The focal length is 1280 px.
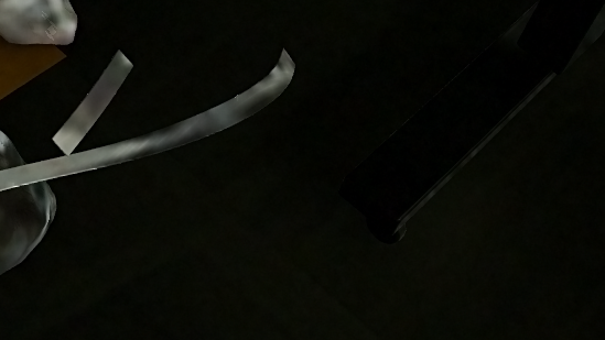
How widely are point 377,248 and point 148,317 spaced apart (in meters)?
0.231

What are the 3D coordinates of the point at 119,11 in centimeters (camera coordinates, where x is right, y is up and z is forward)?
(-18.6, 16.2, 128.9)

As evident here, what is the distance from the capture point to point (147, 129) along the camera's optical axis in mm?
1211

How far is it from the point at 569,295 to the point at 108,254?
17.03 inches

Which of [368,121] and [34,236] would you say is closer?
[34,236]

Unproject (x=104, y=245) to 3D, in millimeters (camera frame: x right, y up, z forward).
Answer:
(-176, -68, 1126)

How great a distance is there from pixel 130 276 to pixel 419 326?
262mm

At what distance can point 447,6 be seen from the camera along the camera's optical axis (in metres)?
1.402

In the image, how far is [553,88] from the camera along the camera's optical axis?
4.482 ft

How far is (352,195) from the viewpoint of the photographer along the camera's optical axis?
114.2cm

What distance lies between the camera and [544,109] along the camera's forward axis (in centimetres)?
134.5

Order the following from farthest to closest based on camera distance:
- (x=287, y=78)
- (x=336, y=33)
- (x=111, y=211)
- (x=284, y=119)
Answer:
(x=336, y=33) → (x=284, y=119) → (x=111, y=211) → (x=287, y=78)

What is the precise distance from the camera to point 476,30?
139.1 centimetres

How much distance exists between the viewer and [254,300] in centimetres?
112.9

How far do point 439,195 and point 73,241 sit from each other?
360 mm

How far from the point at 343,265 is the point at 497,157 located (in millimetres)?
221

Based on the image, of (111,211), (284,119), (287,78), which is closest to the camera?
(287,78)

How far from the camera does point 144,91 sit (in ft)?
4.057

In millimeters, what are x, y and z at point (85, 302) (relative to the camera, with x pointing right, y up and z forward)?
(-186, -114, 1089)

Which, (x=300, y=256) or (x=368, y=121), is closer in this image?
(x=300, y=256)

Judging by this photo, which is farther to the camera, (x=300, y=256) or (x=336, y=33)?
(x=336, y=33)

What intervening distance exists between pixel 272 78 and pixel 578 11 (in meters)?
0.345

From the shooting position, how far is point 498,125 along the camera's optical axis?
1217 millimetres
